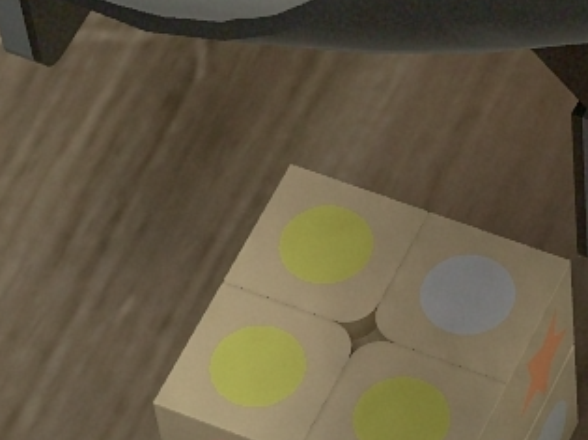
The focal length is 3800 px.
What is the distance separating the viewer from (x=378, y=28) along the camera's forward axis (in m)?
0.259

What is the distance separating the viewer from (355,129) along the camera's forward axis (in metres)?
0.674

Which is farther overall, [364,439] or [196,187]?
[196,187]

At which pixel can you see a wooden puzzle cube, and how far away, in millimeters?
[305,349], 590 millimeters

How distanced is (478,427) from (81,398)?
9.3 cm

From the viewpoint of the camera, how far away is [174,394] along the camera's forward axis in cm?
58.7

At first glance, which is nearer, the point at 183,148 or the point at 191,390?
the point at 191,390

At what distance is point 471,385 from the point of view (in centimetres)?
58.4

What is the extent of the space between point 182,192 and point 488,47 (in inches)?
15.90

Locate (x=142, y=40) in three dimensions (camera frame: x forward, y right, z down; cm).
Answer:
(68.9, -2.7, -3.3)

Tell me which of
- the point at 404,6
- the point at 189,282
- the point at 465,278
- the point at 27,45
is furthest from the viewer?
the point at 189,282

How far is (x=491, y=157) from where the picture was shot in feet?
2.191

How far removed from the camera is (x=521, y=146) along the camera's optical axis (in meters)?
0.669

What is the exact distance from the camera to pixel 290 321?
23.35 inches

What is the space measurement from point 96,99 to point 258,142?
1.24 inches

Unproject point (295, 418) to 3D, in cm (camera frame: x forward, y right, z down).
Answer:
(58.3, 0.0, 3.1)

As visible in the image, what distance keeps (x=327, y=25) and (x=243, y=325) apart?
0.337 metres

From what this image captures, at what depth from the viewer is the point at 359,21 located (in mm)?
257
